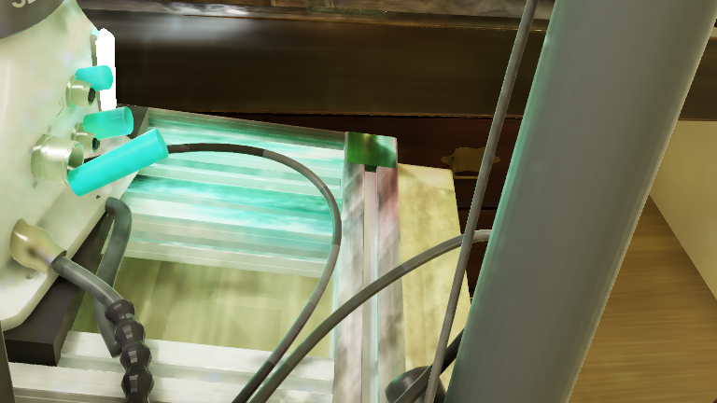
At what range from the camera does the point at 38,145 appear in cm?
39.4

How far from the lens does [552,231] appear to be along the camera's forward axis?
0.268 m

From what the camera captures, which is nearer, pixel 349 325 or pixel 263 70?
pixel 349 325

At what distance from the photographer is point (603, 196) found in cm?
25.8

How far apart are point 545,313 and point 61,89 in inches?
10.65

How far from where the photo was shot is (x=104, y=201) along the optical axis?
44.1cm

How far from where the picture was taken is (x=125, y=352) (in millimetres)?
369

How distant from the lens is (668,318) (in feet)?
5.268

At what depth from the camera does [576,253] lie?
269 millimetres

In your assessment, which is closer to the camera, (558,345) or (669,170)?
(558,345)

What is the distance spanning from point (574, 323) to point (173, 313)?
25.3cm

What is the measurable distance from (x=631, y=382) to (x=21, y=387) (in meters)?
1.294

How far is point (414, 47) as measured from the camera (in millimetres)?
738

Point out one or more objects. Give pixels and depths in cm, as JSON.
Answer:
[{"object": "black ribbed tube", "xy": [137, 366], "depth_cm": 36.4}]

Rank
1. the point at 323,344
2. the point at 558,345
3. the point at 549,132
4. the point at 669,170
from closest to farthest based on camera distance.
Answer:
the point at 549,132, the point at 558,345, the point at 323,344, the point at 669,170

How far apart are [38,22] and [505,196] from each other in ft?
0.809

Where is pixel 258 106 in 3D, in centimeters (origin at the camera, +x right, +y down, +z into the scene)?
(-9.4, -8.9, 75.0)

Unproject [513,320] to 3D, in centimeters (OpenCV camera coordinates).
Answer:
(5.6, 4.3, 29.0)
